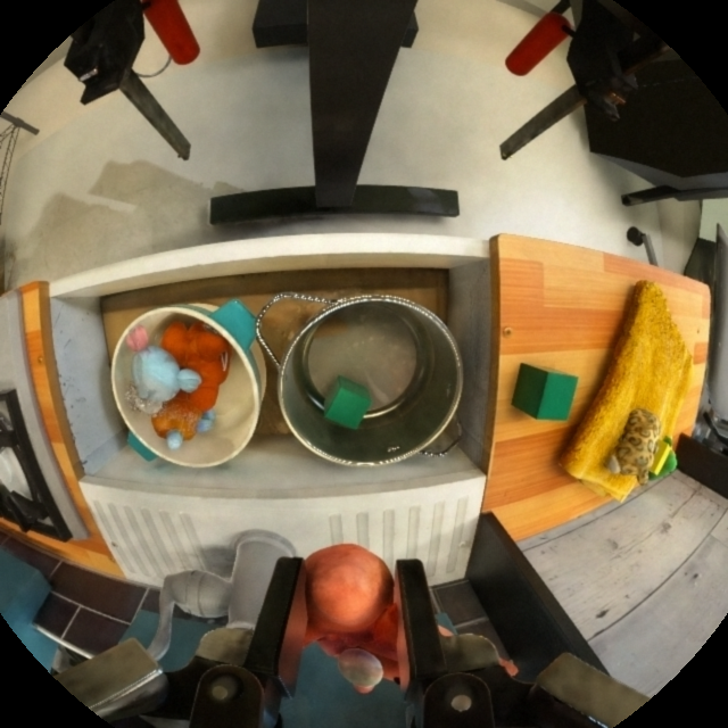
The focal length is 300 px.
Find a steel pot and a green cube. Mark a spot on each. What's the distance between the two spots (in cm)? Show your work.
Steel pot: pixel (420, 353), depth ≈ 26.7 cm
Green cube: pixel (344, 395), depth ≈ 23.7 cm
Offset in the image plane ≈ 7.4 cm
Depth offset = 26.7 − 23.7 = 3.0 cm
Straight-line distance = √(offset in the image plane² + depth offset²) = √(7.4² + 3.0²) = 8.0 cm
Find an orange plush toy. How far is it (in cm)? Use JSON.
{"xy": [214, 350], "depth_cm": 18.7}
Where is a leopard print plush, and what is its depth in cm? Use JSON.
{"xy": [646, 427], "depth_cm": 16.3}
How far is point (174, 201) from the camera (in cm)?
61.1
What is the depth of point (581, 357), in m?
0.19
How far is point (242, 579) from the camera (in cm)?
13.9
